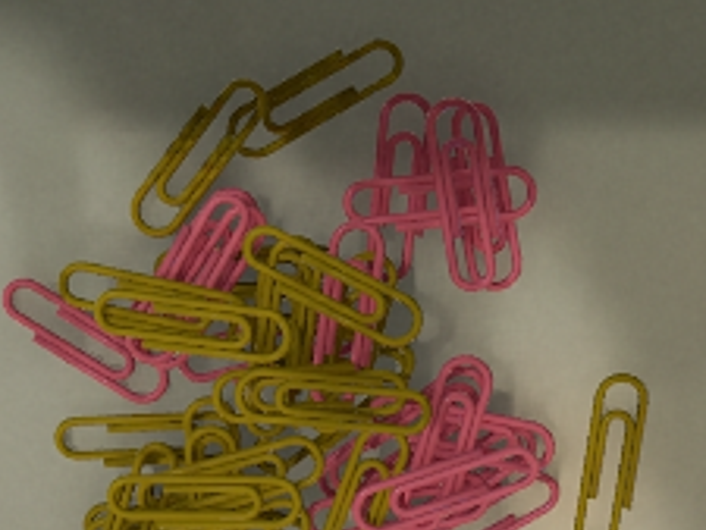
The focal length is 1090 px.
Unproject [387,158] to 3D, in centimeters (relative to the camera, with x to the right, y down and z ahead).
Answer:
(0.5, -1.6, 16.4)

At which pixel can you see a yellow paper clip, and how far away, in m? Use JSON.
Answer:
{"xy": [629, 468], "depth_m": 0.172}

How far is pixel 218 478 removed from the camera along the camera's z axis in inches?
6.47

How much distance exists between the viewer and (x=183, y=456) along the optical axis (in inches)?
6.86

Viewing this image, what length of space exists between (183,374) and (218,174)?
0.032 m

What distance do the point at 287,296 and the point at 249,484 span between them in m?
0.029

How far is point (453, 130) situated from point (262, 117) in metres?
0.029

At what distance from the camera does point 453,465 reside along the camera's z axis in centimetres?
16.5

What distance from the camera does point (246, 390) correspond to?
16.8cm

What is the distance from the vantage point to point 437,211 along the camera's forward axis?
0.537ft

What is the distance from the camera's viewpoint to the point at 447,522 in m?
0.170

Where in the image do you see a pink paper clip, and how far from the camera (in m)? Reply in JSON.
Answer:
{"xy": [186, 239], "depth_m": 0.162}

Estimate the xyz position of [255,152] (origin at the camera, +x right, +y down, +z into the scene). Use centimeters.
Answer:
(-1.5, -1.7, 16.5)

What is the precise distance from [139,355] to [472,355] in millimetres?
50

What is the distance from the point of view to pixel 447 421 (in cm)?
16.7

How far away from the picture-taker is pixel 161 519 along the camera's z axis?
0.166 meters
